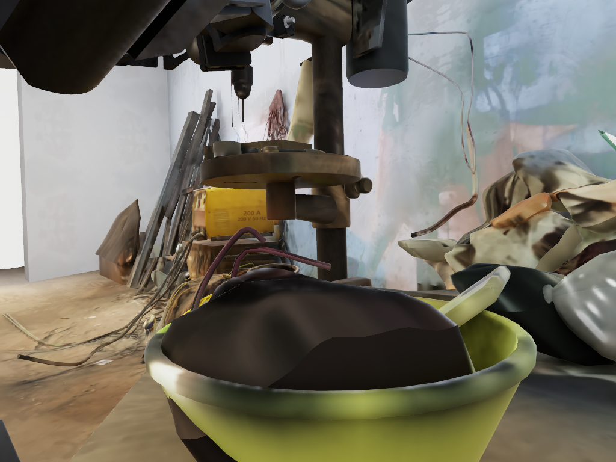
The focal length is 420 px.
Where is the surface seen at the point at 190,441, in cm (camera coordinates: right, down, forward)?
(-4.5, 8.0, 16.2)

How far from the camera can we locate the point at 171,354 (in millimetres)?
187

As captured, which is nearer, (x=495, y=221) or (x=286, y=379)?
(x=286, y=379)

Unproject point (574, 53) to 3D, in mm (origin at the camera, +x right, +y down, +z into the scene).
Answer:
(679, -451, 1078)

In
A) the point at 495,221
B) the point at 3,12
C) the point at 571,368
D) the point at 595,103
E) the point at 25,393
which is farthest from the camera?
the point at 25,393

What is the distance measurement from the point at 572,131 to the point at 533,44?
274 mm

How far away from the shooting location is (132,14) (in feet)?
0.725

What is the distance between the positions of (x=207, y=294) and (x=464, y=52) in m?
1.296

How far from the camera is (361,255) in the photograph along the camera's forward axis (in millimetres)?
1803

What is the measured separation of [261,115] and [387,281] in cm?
139.7

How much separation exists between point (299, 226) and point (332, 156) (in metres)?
1.407

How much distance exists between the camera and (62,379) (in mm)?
1565

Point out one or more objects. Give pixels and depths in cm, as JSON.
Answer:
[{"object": "pale flat block", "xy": [470, 307], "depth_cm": 21.0}, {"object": "drill press spindle", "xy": [242, 81], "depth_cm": 102.3}]

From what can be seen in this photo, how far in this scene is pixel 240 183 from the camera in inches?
37.76

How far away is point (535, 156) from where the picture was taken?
984mm

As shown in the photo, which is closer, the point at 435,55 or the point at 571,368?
the point at 571,368

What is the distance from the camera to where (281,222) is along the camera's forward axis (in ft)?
7.849

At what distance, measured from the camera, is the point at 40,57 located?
218mm
